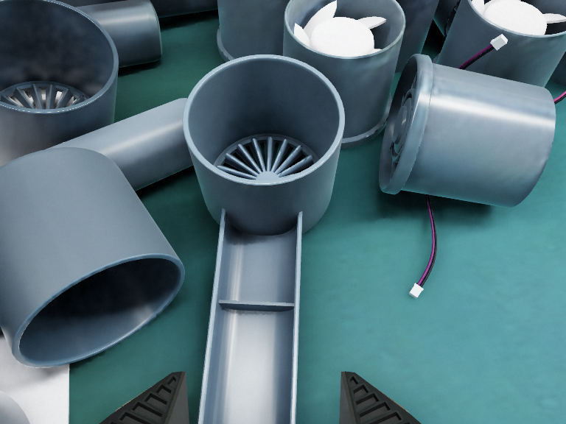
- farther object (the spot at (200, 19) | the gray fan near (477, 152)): The spot at (200, 19)
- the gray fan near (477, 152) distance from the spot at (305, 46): 0.082m
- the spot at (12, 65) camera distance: 0.227m
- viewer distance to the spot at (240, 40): 0.256m
